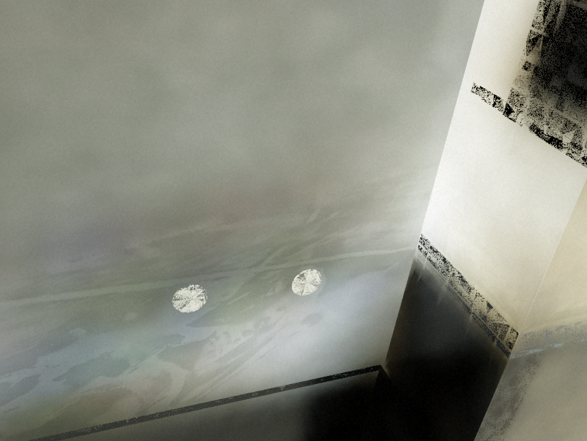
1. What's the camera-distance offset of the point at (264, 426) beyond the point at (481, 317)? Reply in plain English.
Around 248 mm, I think.
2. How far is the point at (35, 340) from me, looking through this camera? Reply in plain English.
About 809 mm.
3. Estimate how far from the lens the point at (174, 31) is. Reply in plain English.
Roughly 666 mm.
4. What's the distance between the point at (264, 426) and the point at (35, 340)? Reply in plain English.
They're about 454 mm apart.
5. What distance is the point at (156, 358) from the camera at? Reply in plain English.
I'd estimate 902 mm.
